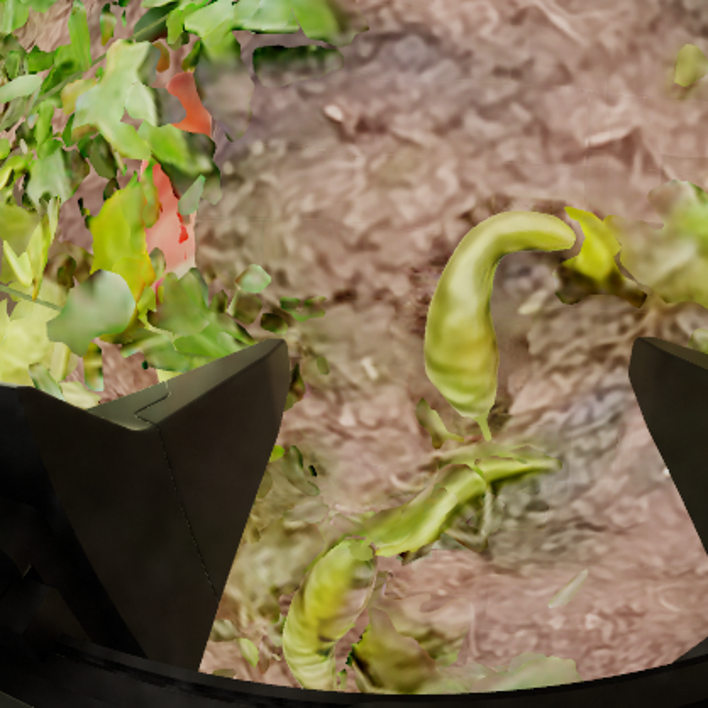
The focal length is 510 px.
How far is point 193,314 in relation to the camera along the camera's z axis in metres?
0.125

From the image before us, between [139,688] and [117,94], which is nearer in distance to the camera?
[139,688]

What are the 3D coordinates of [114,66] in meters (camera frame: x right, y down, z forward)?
(-0.059, -0.064, 0.097)

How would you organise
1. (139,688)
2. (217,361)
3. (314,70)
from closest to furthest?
1. (139,688)
2. (217,361)
3. (314,70)

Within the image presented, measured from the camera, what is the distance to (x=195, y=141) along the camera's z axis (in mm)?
109

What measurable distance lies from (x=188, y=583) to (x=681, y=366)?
0.093 m

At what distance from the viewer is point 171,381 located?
0.081m

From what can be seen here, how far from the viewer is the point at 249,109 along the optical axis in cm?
11.7

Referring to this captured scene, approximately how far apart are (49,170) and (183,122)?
43 mm

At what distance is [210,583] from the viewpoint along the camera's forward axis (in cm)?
7.8

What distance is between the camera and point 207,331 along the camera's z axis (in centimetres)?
12.7

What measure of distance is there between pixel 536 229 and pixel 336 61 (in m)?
0.066

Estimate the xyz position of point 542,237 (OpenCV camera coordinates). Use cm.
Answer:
(4.6, -2.8, 11.5)

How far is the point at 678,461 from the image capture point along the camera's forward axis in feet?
0.274

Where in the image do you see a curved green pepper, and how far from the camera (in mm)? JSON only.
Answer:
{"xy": [326, 583], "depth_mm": 164}

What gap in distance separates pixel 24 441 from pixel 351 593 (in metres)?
0.143

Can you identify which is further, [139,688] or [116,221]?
[116,221]

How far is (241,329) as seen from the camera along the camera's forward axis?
0.122 m
